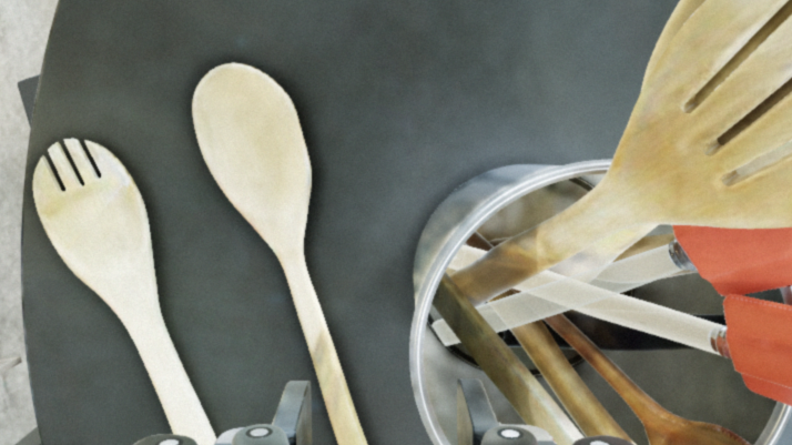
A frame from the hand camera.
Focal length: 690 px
Question: The wooden fork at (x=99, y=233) — how much sideways and how much up or down to line up?
Answer: 0.166 m to the left, 0.025 m up

Question: The surface at (x=485, y=163) — how much sideways and how much up or down to line up?
Answer: 0.060 m to the right, 0.065 m up

Question: The surface at (x=426, y=236) — how much sideways and how much up or down to line up?
Answer: 0.023 m to the right, 0.028 m up

Question: The surface at (x=757, y=331) — how much sideways and how much up or down to line up?
Answer: 0.127 m to the right, 0.013 m up

Question: Please estimate the fingertips' distance from the utensil located at (x=545, y=351).
Answer: 0.145 m

Question: Estimate the camera's range to the wooden fork.
Answer: 0.403 m

